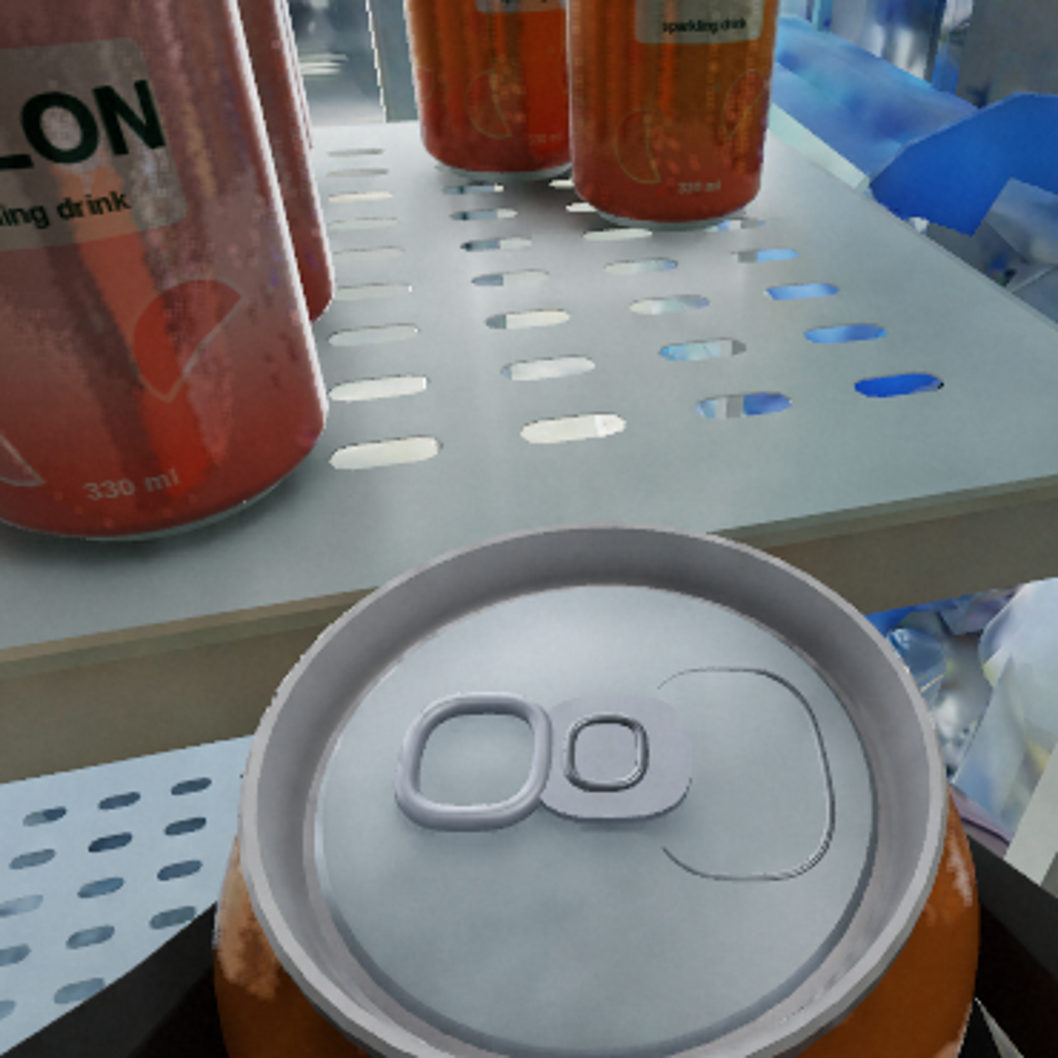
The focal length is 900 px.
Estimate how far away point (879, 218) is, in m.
0.309
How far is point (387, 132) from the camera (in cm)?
38.7
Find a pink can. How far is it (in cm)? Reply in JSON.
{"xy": [7, 207], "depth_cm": 11.9}
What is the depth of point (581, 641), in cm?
8.5
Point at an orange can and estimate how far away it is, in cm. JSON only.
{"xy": [673, 930], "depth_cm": 6.2}
